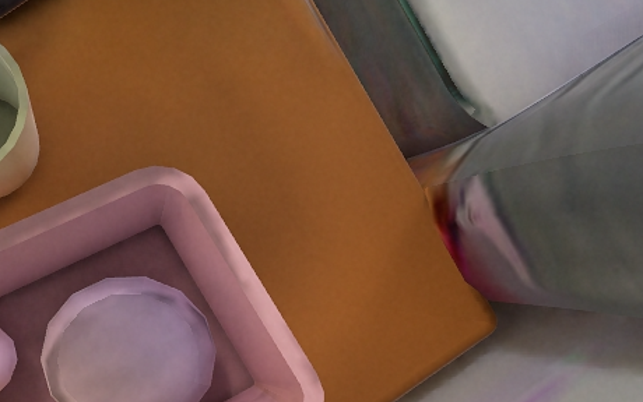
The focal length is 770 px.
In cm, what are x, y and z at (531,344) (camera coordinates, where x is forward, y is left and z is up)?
(51.1, -13.9, -9.4)

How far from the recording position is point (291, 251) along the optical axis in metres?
0.494

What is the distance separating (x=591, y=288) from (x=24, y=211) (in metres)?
0.320

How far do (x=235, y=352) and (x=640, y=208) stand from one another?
0.260 m

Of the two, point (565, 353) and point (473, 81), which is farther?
point (473, 81)

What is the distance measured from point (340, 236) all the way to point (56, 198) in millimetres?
177

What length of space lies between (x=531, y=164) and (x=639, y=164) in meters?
0.079

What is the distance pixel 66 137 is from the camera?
0.470 meters

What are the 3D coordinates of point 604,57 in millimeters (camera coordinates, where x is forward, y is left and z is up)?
(550, -203, 103)

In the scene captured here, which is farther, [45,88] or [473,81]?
[473,81]

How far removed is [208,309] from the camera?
1.554 ft

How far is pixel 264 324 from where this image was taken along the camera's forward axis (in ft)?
1.281

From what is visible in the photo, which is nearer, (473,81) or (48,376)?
(48,376)

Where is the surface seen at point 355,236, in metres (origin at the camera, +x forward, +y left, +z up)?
(0.506, -0.022, -0.023)

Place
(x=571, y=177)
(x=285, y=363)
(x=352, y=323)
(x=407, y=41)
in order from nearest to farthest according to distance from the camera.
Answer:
1. (x=571, y=177)
2. (x=285, y=363)
3. (x=352, y=323)
4. (x=407, y=41)

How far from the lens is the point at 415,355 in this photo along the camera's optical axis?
50.5 centimetres

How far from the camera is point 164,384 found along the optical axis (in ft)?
1.271

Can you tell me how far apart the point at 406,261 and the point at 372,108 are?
0.348 feet

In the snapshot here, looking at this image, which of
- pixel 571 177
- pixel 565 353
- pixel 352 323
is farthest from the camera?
pixel 352 323

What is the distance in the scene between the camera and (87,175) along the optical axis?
0.470 metres

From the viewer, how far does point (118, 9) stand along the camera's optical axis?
487 millimetres

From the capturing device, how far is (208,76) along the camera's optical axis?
0.495 metres

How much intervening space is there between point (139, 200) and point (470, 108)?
9.57 inches
